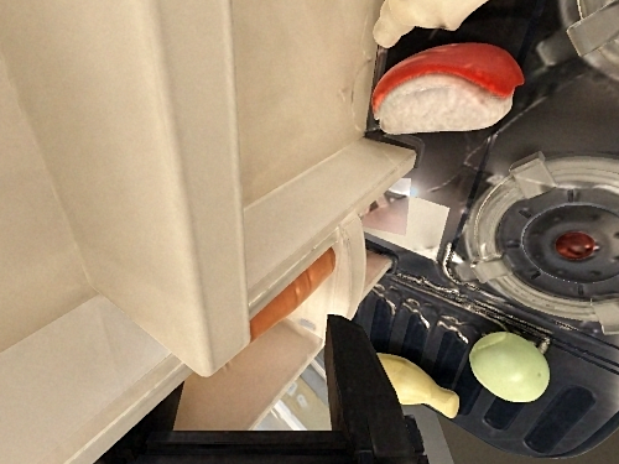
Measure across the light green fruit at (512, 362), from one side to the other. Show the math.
True size: about 3.3 cm
Edges: (491, 391), (529, 341)
Apparent size = sqrt((529 - 491)^2 + (391 - 341)^2) = 63 px
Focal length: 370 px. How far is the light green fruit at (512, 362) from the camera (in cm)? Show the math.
Depth = focal length * true size / apparent size = 370 * 3.3 / 63 = 19.4 cm
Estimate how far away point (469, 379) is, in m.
0.24
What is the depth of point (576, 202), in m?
0.16
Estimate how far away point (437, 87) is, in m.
0.15
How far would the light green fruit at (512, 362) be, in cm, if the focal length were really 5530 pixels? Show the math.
Depth = focal length * true size / apparent size = 5530 * 3.3 / 63 = 289.7 cm
